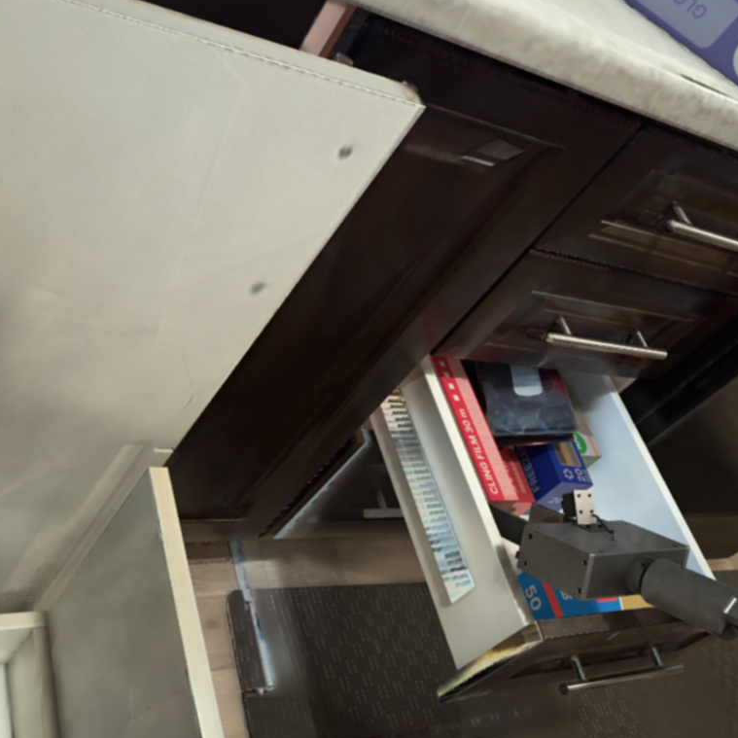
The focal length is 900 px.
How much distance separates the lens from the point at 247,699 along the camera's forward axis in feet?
3.95

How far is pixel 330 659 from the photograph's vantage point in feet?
4.29

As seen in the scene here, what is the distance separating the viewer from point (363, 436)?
3.573 feet

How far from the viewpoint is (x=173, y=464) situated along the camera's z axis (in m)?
1.01

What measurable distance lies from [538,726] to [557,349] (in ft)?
2.35

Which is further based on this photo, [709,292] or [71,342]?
[709,292]

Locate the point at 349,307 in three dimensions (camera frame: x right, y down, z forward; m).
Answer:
(-0.019, -0.058, 0.861)

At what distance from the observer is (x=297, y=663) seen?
127.5cm

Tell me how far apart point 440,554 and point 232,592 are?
1.445 feet

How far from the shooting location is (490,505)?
955 millimetres

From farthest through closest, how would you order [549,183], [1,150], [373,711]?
[373,711] → [549,183] → [1,150]

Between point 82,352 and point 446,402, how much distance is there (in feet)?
1.58

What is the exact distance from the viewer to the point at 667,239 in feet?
3.00

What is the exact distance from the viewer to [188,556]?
1294 mm

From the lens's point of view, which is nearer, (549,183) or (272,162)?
(272,162)

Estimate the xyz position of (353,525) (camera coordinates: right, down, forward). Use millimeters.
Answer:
(-22, 224, 1289)

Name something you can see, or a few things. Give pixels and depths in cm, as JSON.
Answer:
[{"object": "kitchen drawer", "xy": [423, 440], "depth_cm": 100.9}]

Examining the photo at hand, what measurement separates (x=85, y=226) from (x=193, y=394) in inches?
8.73
